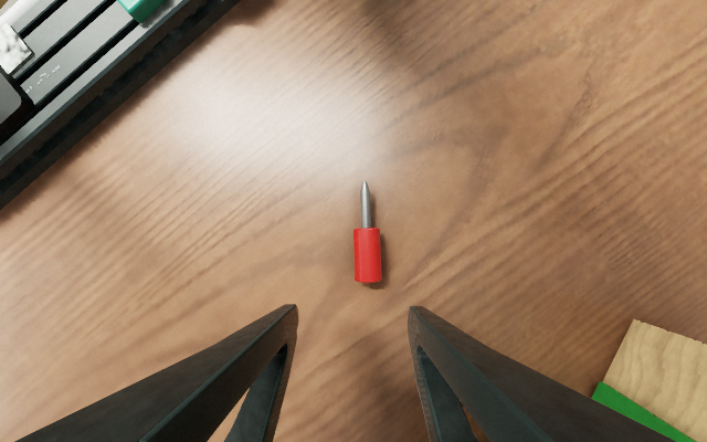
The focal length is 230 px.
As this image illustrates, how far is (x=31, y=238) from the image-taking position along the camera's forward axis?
0.493 ft

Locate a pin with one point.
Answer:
[367,238]

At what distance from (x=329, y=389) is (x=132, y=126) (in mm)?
208

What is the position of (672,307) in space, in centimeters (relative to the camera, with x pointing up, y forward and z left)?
(-5.0, 13.4, -18.5)

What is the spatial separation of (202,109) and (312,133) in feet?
0.238

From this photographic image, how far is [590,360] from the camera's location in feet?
0.442

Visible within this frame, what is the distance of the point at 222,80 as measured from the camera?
14.8cm

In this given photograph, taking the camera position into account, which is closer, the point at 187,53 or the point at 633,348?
the point at 633,348

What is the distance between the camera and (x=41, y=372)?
0.483ft

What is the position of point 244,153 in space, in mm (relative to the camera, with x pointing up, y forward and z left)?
(43, 146, 69)

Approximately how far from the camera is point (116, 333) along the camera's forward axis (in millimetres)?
146

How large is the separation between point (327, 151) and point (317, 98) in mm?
34

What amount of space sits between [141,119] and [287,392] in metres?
0.196

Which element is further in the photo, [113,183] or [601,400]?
[113,183]

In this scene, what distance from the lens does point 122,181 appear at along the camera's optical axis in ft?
0.488

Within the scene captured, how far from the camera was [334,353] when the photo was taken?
0.141 m

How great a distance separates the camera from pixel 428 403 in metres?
0.066
